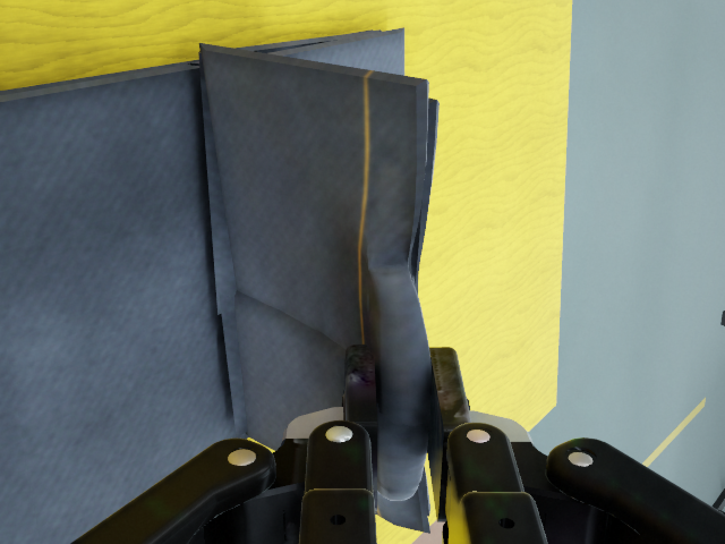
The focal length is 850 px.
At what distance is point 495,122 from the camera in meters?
0.404

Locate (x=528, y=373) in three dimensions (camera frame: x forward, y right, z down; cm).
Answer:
(49.1, 9.6, 5.9)

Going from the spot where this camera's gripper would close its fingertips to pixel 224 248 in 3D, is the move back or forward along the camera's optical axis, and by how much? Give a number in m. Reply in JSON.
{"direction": "forward", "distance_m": 0.052}

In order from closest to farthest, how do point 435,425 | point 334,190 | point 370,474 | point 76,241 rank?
point 370,474 < point 435,425 < point 334,190 < point 76,241

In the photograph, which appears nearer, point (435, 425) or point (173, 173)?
point (435, 425)

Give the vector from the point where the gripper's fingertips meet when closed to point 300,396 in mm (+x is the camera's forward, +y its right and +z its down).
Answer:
(44, -26, 11)

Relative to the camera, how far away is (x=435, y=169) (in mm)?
372

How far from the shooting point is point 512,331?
1.521 feet

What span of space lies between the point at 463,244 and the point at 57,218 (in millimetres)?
223

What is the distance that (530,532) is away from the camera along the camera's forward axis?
0.129 metres

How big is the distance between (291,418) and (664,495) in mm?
135

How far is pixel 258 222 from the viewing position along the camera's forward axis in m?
0.240

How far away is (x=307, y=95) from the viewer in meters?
0.205

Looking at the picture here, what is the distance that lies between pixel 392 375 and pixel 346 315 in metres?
0.032

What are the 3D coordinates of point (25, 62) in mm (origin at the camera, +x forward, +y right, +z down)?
(215, -85, -53)

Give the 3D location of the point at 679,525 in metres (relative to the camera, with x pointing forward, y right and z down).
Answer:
(0.137, 0.051, 0.041)

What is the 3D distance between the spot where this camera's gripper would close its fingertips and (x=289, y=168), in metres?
0.061

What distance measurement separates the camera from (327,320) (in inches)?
8.96

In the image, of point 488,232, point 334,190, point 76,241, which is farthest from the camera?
point 488,232

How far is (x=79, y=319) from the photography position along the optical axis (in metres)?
0.233

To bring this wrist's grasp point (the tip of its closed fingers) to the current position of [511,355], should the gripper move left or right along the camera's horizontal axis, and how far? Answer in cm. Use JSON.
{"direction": "right", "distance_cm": 7.5}

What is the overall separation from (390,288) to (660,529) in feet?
0.254

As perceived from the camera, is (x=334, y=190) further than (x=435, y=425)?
Yes

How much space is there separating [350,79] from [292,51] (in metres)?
0.074

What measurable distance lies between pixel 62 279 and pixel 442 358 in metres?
0.105

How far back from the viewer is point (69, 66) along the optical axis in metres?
0.225

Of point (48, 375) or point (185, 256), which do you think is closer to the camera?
point (48, 375)
